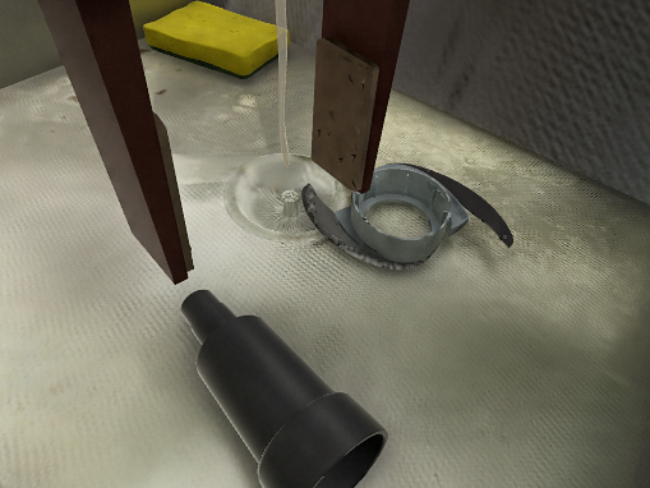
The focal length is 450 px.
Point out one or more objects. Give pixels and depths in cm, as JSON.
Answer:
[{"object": "grey food processor blade", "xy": [434, 197], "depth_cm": 29.1}, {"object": "dark stepped cylinder", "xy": [267, 385], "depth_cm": 17.4}]

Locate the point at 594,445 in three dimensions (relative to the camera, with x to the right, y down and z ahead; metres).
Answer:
(0.126, 0.094, 0.201)

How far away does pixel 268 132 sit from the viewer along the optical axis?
36.0cm

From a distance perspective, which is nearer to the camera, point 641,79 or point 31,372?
point 31,372

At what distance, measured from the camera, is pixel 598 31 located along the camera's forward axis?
295mm

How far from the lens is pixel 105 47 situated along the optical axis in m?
0.071

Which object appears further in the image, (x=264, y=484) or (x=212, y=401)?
(x=212, y=401)

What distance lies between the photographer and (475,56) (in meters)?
0.355

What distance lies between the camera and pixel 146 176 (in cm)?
8.8

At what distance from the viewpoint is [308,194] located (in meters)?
0.304

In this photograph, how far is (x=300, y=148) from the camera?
1.141 feet

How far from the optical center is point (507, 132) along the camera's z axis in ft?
1.209

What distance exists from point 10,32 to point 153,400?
0.322 metres

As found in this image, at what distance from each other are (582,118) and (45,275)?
1.208 feet

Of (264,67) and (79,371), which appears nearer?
(79,371)

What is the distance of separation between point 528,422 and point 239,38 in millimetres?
376

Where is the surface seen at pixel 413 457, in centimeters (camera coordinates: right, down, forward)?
(3.9, 9.5, 19.6)

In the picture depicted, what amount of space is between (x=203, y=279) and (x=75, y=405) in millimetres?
85
